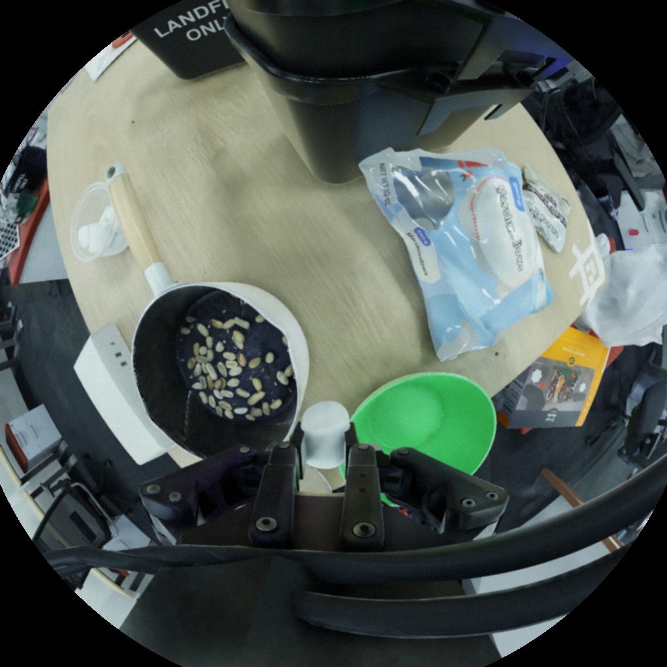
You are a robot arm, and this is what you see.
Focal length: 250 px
Q: Verify: the black stacked bin seen at (427, 111) has smaller depth from the camera than the pot seen at (169, 399). (Y/N)
A: Y.
Q: Range to the surface at (437, 329)? Say it as you would aloud.
A: Two hundred twenty-three millimetres.
Q: What's farther from the viewpoint: the surface at (464, 86) or the surface at (420, 137)?
A: The surface at (420, 137).
Q: Give me the depth of the blue marshmallow bag seen at (462, 207). Say it as you would aloud.
A: One hundred sixty millimetres.
Q: depth of the surface at (146, 276)
Say it as you would aloud.
A: One hundred sixty-eight millimetres.
Q: Q: distance between the pot seen at (169, 399) and the black stacked bin seen at (427, 111)? Say it as you would aloud.
A: Three hundred fourteen millimetres.
Q: What's the z-distance of the surface at (329, 170) from the camera? Say it as you would aloud.
A: One hundred seventy-two millimetres.
